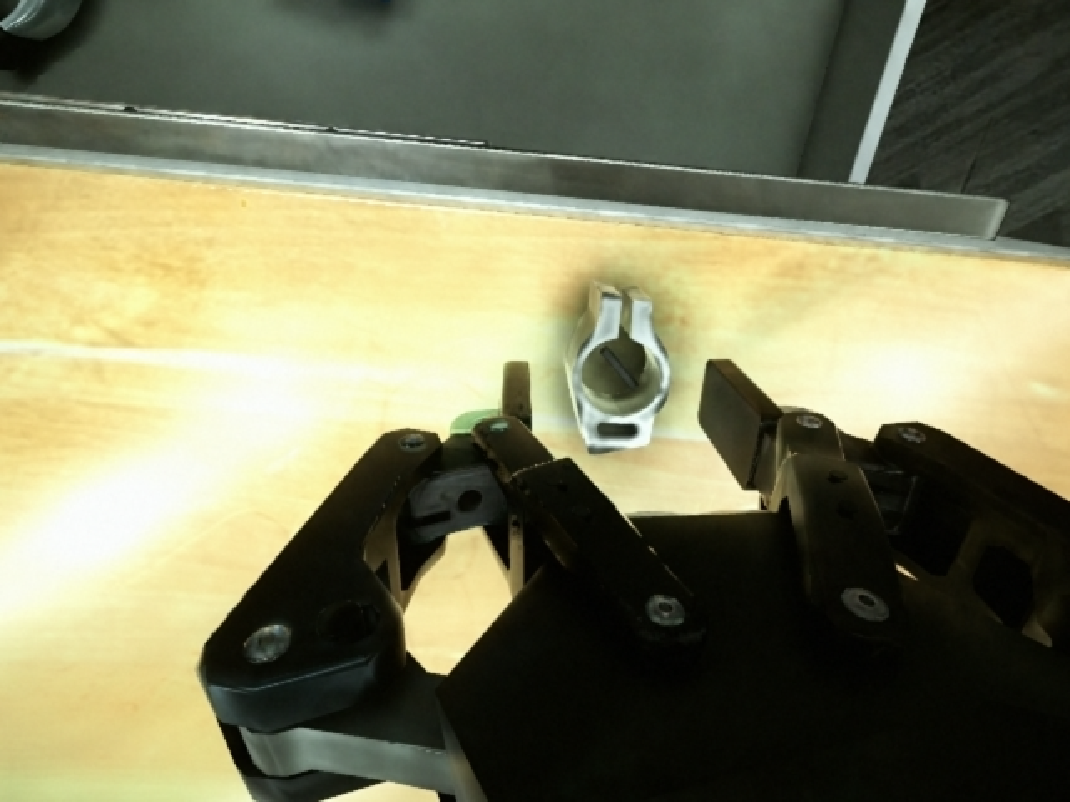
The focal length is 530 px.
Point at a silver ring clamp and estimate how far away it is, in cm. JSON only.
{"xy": [607, 416], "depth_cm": 17.1}
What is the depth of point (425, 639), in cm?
23.4
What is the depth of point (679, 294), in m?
0.172
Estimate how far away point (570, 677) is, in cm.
6.3
